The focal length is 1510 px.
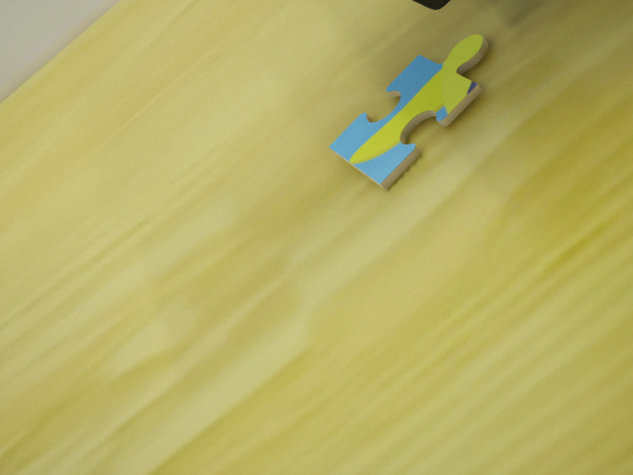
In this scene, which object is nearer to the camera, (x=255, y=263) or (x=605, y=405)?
(x=605, y=405)

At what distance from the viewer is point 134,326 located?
36.0 cm

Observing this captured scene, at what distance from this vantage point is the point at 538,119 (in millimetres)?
304

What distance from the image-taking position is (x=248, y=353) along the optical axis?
0.318 meters

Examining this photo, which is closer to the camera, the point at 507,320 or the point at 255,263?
the point at 507,320

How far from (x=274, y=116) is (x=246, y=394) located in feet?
0.331

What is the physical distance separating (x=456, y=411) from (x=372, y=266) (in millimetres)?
55

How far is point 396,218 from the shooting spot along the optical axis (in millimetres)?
315

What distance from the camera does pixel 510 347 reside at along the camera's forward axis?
262mm

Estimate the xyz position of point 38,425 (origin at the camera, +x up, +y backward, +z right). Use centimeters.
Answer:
(-4.5, -35.9, -6.6)

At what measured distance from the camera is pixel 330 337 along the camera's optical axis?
301 millimetres

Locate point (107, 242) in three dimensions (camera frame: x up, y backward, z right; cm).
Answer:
(-0.1, -40.3, -5.6)

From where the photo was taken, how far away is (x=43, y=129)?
1.631 feet

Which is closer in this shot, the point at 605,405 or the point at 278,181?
the point at 605,405

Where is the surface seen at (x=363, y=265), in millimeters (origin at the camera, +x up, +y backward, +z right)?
(-6, -311, 10)

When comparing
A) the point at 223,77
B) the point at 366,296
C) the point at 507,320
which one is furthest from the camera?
the point at 223,77

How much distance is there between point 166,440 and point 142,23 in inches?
8.64

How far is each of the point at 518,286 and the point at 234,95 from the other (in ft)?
0.524

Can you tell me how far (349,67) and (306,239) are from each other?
0.062 meters

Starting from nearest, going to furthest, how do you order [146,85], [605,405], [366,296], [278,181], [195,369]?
1. [605,405]
2. [366,296]
3. [195,369]
4. [278,181]
5. [146,85]

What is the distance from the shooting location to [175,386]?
1.079 ft

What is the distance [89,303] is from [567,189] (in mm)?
150

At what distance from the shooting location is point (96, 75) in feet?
1.635
